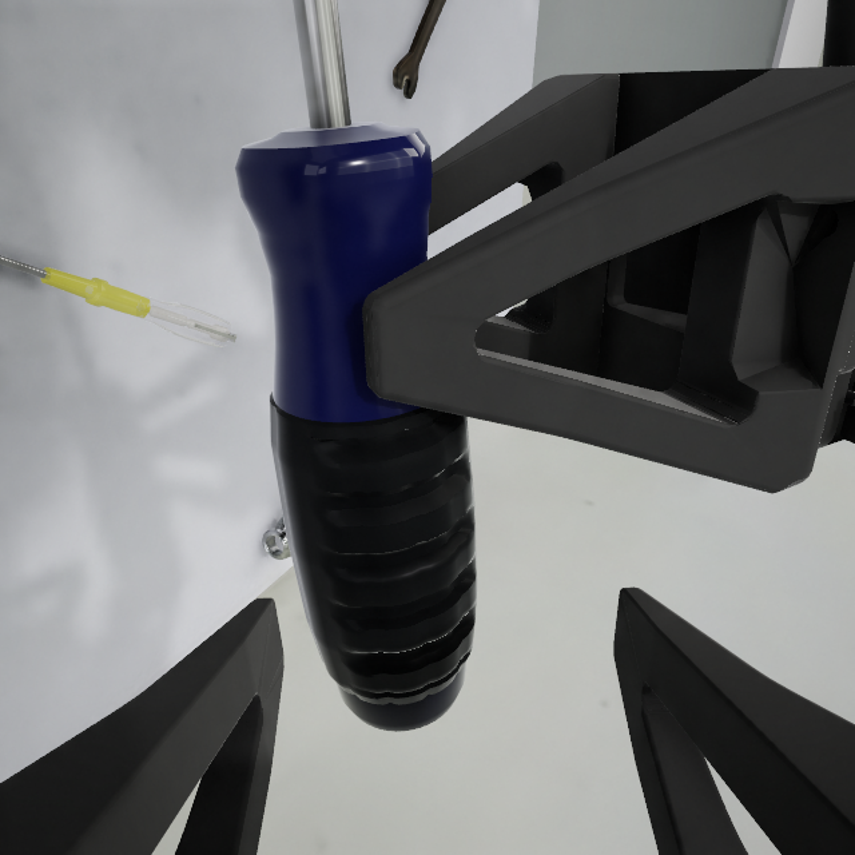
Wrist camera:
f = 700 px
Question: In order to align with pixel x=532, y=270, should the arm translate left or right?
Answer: right

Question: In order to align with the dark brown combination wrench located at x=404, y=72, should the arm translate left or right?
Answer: left

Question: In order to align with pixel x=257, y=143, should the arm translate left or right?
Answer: left

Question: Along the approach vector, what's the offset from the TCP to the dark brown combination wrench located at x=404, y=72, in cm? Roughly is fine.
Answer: 41 cm

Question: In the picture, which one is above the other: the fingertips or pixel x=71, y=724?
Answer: the fingertips

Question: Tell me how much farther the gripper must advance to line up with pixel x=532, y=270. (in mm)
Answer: 10 mm

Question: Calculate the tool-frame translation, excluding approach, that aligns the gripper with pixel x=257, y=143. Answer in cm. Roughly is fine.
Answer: 3 cm to the left, 7 cm up

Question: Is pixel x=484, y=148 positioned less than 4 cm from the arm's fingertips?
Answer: no

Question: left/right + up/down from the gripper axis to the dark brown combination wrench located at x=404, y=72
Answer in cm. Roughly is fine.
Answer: 2 cm to the left, 8 cm up

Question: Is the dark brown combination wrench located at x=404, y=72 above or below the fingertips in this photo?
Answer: above

